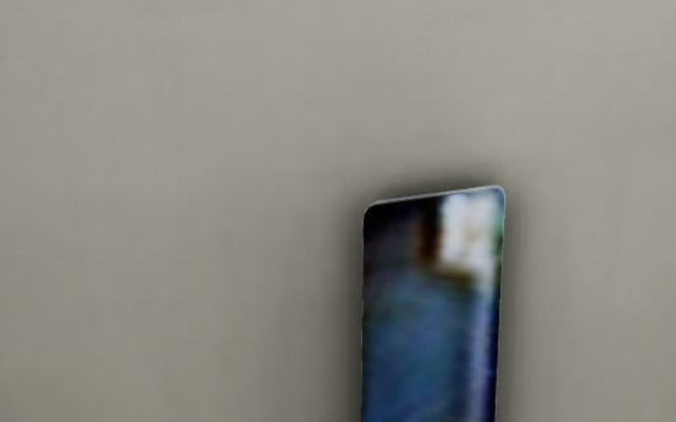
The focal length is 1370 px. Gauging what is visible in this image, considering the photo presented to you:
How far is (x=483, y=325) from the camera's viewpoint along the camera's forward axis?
0.657 ft

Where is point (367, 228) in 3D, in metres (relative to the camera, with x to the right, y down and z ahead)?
(0.004, 0.003, 0.201)

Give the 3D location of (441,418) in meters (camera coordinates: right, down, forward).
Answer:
(0.015, 0.030, 0.202)

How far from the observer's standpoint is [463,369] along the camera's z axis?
20.1 cm

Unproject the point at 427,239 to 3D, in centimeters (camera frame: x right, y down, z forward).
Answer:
(1.3, 0.4, 20.1)

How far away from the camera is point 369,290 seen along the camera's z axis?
0.663 feet

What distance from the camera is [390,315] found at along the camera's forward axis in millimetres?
202

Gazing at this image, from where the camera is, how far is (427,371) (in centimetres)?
20.2

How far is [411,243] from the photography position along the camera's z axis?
7.91 inches

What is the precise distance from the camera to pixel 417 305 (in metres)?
0.201

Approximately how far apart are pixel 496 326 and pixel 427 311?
0.010m

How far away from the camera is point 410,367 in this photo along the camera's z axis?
20.2 cm

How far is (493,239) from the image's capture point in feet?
0.655

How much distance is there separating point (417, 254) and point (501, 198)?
15mm
